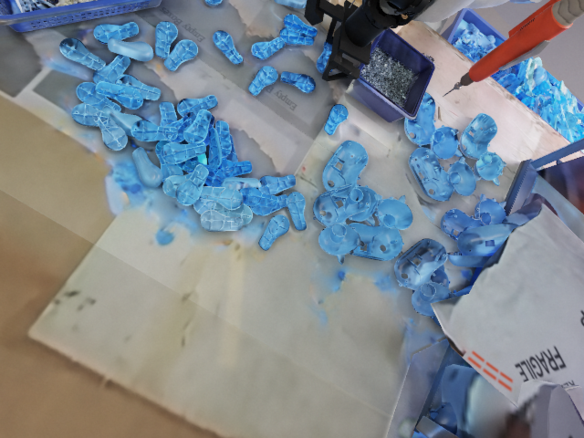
How far into the scene is the dark blue screw box @ x=385, y=110, counting from the camera in cm? Reply in plain English.
Roughly 75.8 centimetres.
Estimate how far from the lens the blue plastic shell @ x=414, y=283 is. In cm, please. Reply in plain English.
Around 72.7 centimetres.
Looking at this photo, what's the depth of point x=331, y=239 in cm? Reply in plain English.
Around 68.9 centimetres.
Which is the closer of the two, the blue ribbed plastic cover @ x=102, y=90 or point x=488, y=142? Reply in plain English.
The blue ribbed plastic cover @ x=102, y=90, by the look of it.
